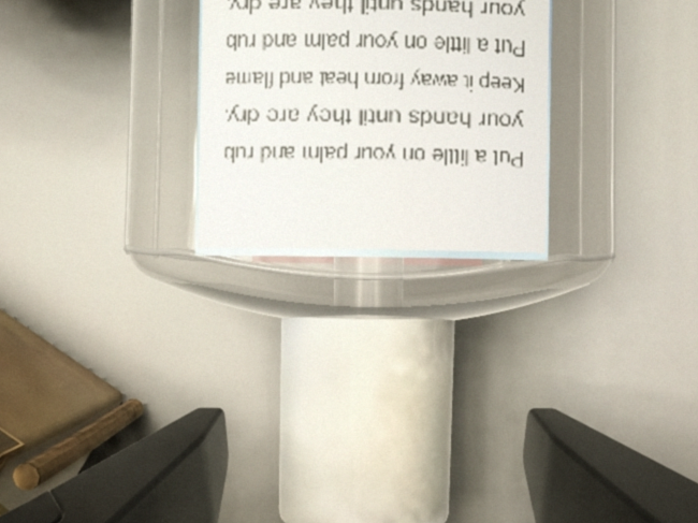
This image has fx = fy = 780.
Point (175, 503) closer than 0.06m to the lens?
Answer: No
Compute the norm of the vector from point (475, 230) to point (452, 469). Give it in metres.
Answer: The distance is about 0.066m.
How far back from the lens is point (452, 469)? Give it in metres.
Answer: Looks like 0.151m.
